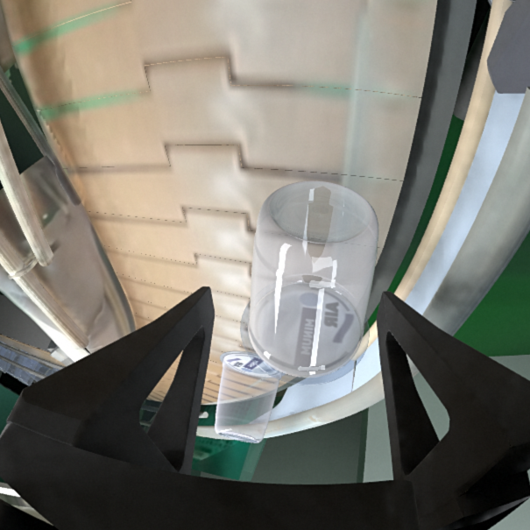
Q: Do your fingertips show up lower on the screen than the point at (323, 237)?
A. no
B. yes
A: B. yes
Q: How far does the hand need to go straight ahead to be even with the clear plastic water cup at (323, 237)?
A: 0.6 cm
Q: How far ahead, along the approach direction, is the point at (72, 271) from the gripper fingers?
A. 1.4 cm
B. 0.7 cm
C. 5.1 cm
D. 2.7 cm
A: C. 5.1 cm
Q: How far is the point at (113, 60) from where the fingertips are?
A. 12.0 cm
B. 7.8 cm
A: A. 12.0 cm
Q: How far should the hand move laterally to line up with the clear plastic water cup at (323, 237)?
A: 0.9 cm right
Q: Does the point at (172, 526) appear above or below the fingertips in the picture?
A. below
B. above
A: A. below
